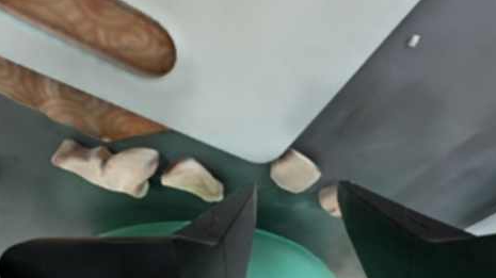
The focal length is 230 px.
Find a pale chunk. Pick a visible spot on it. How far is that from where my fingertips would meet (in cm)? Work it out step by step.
Where the fingertips would meet: at (297, 193), depth ≈ 11.0 cm
Pale chunk: at (303, 170), depth ≈ 12.4 cm
Ahead = object depth − fingertip depth = 12.4 − 11.0 = 1.4 cm
Right of the fingertips ≈ 0.5 cm
Down from the fingertips ≈ -0.8 cm
Total distance = √(ahead² + right² + down²) = √(1.4² + 0.5² + (-0.8)²) = 1.7 cm
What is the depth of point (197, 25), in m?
0.08
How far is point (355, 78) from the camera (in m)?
0.10
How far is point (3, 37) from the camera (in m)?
0.08
